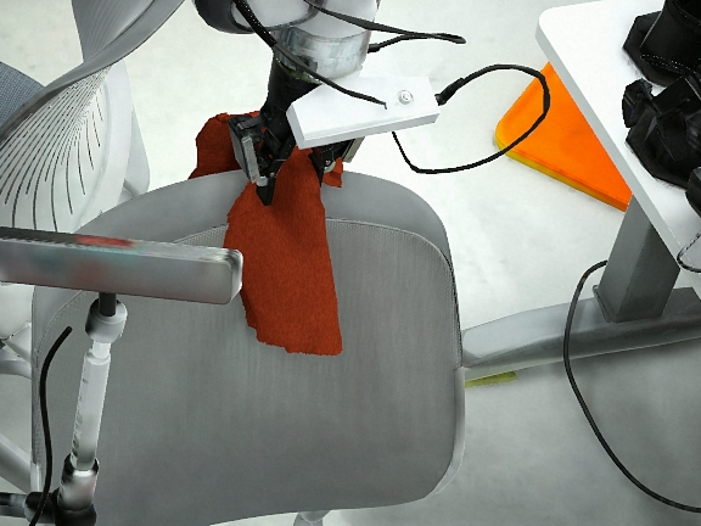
1. For this image, is the camera closer to pixel (x=245, y=228) or not, when compared with pixel (x=536, y=343)?
yes
2. For this image, is the camera closer to pixel (x=285, y=508) or not, when compared with pixel (x=195, y=18)?
yes
3. For this image, is the camera closer to pixel (x=385, y=56) or not, when compared with pixel (x=427, y=323)?
no
4. In this picture, how far from the camera is pixel (x=637, y=309), in m? Reply in plain English.
Pixel (x=637, y=309) lies at roughly 3.32 m from the camera.
5. Work out how far pixel (x=195, y=18) is from pixel (x=285, y=508). Answer in m. Reply in plain English.
As the crow flies, pixel (x=195, y=18) to pixel (x=285, y=508) is 1.44 m.
6. How distant is pixel (x=427, y=323) from pixel (x=536, y=343), in m? Reply in plain English.
The distance separating pixel (x=536, y=343) and pixel (x=427, y=323) is roughly 1.03 m.
